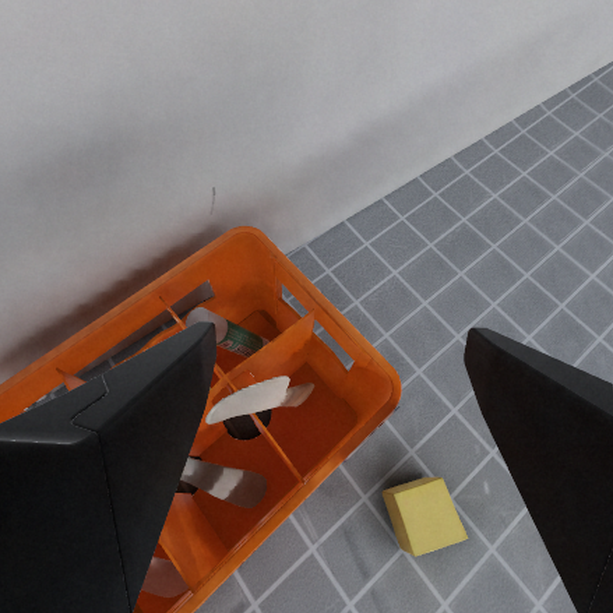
less depth (the spot at pixel (x=520, y=400) vs the spot at pixel (x=501, y=116))	spot at pixel (x=520, y=400)
the spot at pixel (x=91, y=344) distance from the spot at pixel (x=501, y=116) (m)	0.44
distance from camera to the spot at pixel (x=381, y=261) (m)	0.38
far object the spot at pixel (x=515, y=212) vs the spot at pixel (x=91, y=344)	spot at pixel (x=515, y=212)
viewer distance to the spot at pixel (x=469, y=257) (m)	0.39
the spot at pixel (x=478, y=423) depth estimate (m)	0.34
